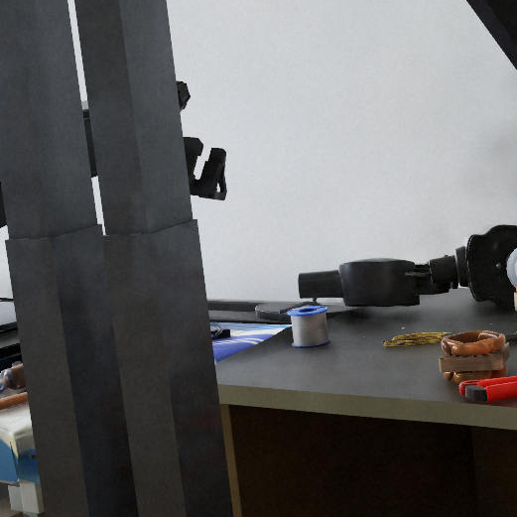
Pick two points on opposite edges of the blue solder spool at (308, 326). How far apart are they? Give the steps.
Actual span ≈ 4.0 cm
Opposite edges: (292, 328), (326, 325)
Span in pixels = √((326 - 292)² + (328 - 325)²) = 34 px
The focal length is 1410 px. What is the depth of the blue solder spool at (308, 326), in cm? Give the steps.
Depth = focal length · actual span / span in pixels = 1410 · 4.0 / 34 = 165.9 cm
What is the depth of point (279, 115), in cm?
211.9
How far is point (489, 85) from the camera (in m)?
1.90
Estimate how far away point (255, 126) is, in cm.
215.0
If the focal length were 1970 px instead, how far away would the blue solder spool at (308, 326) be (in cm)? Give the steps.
Depth = focal length · actual span / span in pixels = 1970 · 4.0 / 34 = 231.8 cm
